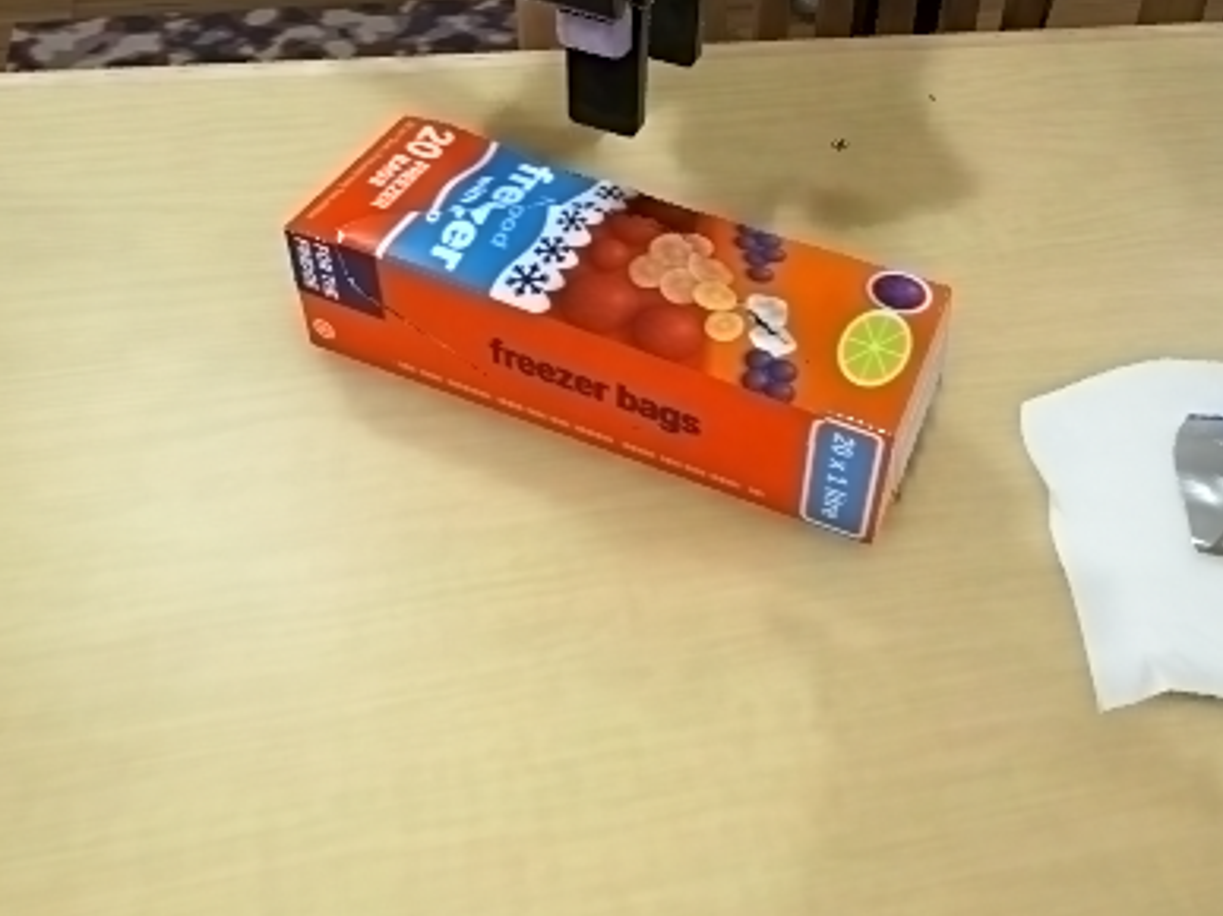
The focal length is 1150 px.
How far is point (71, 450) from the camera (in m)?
0.382
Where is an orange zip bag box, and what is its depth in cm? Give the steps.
Location: (560, 339)
Edges: (313, 201), (922, 420)
Size in pixels = √((922 − 313)² + (420 − 201)²) = 647 px
Actual size ≈ 21.8 cm
Depth = focal length × actual size / size in pixels = 1150 × 21.8 / 647 = 38.7 cm
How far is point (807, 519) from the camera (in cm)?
38.6
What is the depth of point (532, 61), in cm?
56.2
